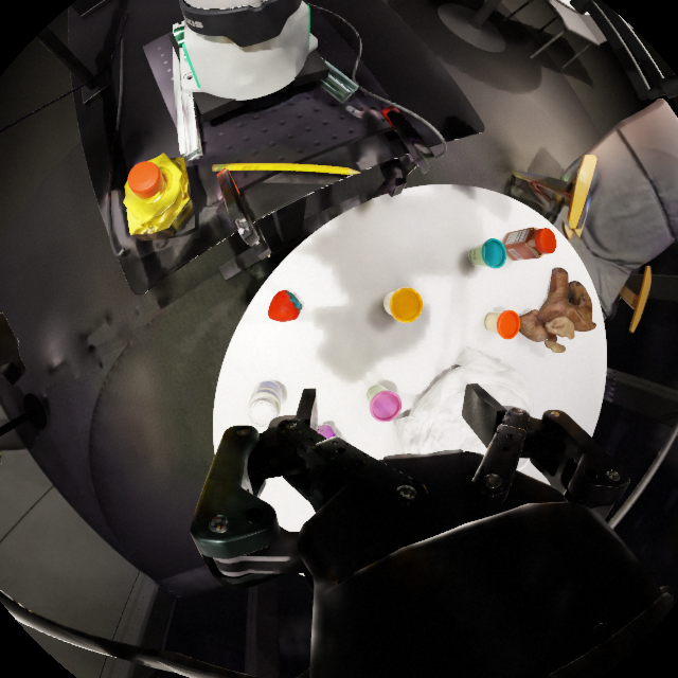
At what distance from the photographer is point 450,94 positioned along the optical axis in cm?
34.3

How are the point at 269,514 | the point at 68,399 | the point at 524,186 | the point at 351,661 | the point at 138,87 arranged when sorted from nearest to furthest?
the point at 351,661 < the point at 269,514 < the point at 138,87 < the point at 68,399 < the point at 524,186

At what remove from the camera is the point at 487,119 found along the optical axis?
1139 millimetres

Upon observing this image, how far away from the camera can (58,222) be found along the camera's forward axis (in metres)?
0.894

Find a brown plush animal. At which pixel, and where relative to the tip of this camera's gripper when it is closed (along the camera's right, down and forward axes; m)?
(553,322), offset (0.374, -0.063, 0.283)

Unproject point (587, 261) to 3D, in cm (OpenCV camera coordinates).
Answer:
(106.7, -33.4, 92.1)

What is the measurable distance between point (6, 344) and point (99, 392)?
4.529 feet

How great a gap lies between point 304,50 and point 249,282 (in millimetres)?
938

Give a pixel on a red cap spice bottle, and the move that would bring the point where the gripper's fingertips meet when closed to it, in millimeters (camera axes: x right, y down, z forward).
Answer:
(513,242), offset (279, -204, 270)

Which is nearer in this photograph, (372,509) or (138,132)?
(372,509)

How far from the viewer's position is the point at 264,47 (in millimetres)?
188

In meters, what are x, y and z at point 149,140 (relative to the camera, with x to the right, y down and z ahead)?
(-0.270, -0.284, 0.293)

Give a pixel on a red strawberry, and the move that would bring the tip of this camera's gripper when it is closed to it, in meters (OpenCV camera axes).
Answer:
(285, 301), offset (-0.104, -0.084, 0.227)

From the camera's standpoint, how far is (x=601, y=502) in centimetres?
6.0

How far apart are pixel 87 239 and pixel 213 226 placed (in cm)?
120.5

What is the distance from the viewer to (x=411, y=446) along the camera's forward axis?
0.454 meters

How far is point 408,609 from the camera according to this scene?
0.028 metres

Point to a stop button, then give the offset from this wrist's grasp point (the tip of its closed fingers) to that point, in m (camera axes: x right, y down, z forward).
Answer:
(154,201), offset (-0.224, -0.175, 0.072)

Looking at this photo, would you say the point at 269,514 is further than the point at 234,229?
No

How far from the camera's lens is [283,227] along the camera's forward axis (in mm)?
786

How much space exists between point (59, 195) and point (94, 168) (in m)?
1.258
